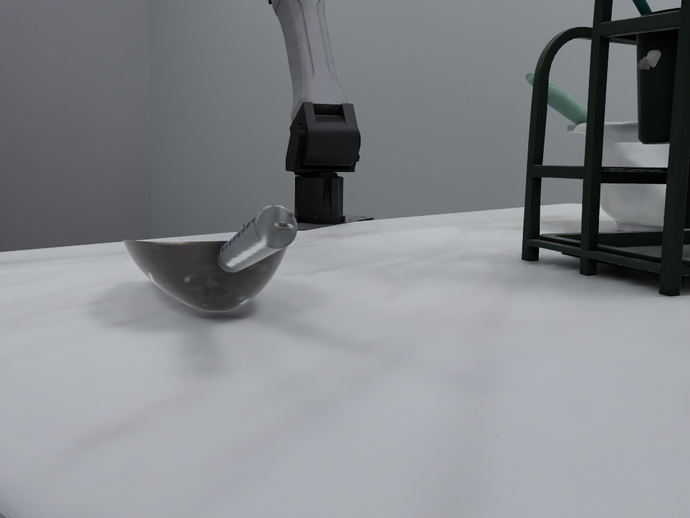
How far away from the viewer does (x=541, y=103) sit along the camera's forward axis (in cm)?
70.3

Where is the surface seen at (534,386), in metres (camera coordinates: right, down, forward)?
(0.084, 0.057, 0.354)

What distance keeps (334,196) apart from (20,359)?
650mm

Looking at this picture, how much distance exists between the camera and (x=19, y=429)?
290 millimetres

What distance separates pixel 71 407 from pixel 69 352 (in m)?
0.085

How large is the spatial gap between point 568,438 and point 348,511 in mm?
102

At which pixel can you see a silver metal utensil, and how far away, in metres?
(209,266), 0.445 metres

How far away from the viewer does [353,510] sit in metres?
0.232

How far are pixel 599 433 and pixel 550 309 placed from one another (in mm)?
226

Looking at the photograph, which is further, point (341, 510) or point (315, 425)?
point (315, 425)

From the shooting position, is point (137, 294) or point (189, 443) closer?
point (189, 443)

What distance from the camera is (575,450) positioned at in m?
0.280

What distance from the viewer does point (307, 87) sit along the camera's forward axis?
98.3cm

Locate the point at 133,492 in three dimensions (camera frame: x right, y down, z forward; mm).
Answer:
(-64, 71, 240)

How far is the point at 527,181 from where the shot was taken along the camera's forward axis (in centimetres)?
71.9

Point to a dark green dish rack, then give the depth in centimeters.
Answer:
(641, 256), 59.8 centimeters

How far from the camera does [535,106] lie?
0.705 metres

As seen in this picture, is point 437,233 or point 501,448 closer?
point 501,448

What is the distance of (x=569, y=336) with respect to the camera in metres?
0.447
